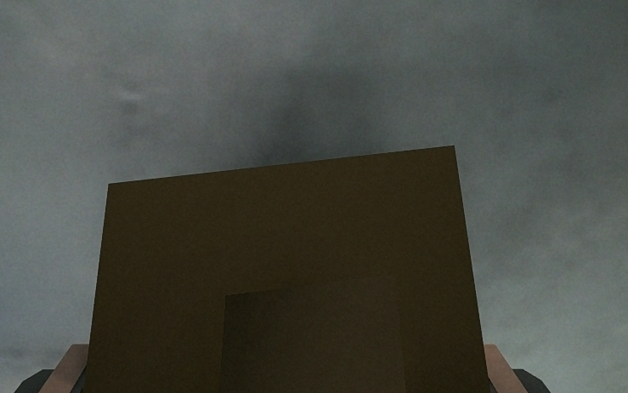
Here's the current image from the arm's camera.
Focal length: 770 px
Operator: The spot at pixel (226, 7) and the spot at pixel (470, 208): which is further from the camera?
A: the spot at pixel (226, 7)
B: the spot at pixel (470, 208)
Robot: B
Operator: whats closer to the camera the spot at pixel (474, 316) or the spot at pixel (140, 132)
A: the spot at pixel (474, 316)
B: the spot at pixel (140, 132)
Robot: A
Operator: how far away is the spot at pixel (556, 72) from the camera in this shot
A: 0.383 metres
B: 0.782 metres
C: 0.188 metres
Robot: C
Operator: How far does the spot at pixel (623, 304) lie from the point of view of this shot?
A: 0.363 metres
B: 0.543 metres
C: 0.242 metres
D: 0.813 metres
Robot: C
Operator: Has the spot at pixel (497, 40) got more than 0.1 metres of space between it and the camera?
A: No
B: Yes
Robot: B
